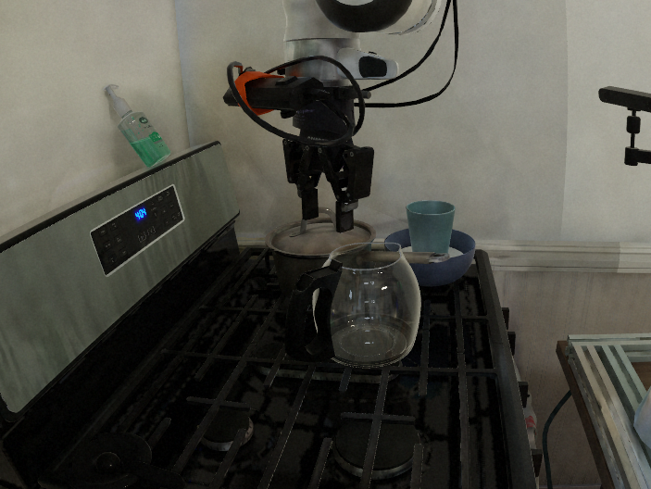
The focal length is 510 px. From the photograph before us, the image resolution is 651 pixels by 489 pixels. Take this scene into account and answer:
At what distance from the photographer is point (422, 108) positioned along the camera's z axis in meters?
1.05

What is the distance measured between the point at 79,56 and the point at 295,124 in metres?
0.47

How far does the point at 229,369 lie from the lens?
0.80m

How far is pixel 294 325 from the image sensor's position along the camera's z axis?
62.6 centimetres

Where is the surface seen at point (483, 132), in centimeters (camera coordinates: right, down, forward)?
(34.1, -24.0, 104.4)

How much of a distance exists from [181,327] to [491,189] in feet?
2.34

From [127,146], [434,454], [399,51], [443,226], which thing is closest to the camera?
[434,454]

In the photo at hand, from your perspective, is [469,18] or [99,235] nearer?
[99,235]

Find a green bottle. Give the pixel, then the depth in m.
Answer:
(134, 130), 0.836 m

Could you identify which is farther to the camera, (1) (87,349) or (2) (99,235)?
(2) (99,235)

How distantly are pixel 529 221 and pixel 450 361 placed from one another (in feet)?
1.55

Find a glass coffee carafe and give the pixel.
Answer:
[362,305]

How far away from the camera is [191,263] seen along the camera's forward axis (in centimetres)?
94.2

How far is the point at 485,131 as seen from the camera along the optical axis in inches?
41.02

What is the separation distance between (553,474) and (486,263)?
2.661 feet

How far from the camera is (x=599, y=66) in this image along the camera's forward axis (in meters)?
0.93

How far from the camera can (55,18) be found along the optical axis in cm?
69.5

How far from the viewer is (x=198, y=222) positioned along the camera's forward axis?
0.94m

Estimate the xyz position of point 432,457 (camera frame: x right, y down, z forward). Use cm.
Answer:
(13.4, 26.2, 58.4)
